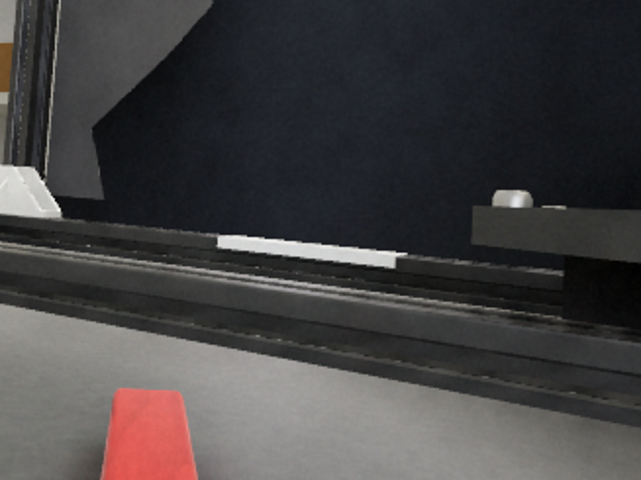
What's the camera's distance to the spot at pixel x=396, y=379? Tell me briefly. The spot at pixel x=396, y=379 sits 0.185 meters from the camera.
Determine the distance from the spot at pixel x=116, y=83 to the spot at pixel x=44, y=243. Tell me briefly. The distance from the spot at pixel x=116, y=83 to the spot at pixel x=44, y=243 is 0.110 meters.
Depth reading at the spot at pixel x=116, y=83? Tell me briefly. Seen from the camera, the spot at pixel x=116, y=83 lies at a depth of 0.450 meters.
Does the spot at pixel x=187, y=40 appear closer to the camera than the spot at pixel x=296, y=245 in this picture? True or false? false
